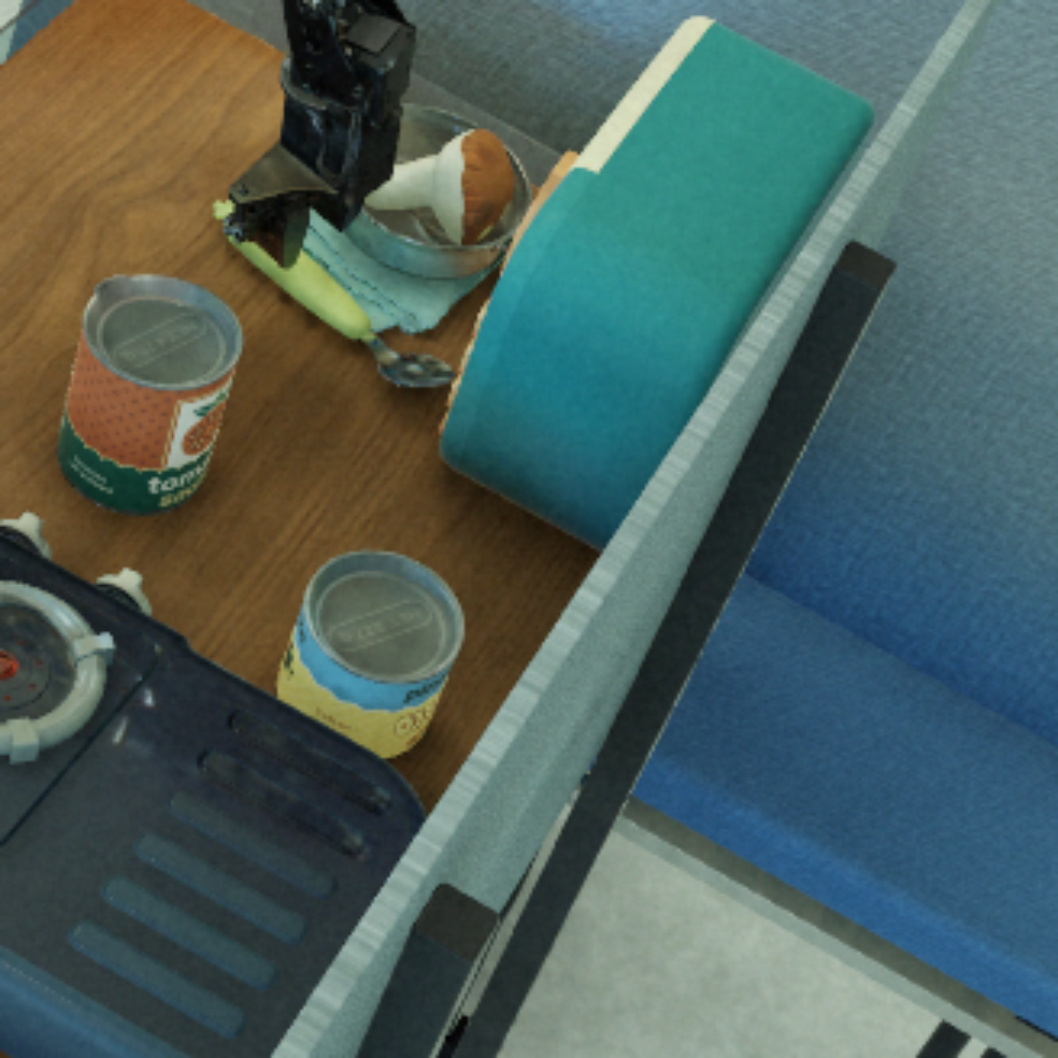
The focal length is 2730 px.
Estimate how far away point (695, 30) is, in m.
1.251
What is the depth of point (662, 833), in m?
1.459
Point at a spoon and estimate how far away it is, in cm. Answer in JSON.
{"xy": [333, 298], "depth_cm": 127.5}
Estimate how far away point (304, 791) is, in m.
1.043
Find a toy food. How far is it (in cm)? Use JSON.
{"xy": [475, 169], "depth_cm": 130.7}
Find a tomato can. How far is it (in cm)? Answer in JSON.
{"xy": [127, 404], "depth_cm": 112.4}
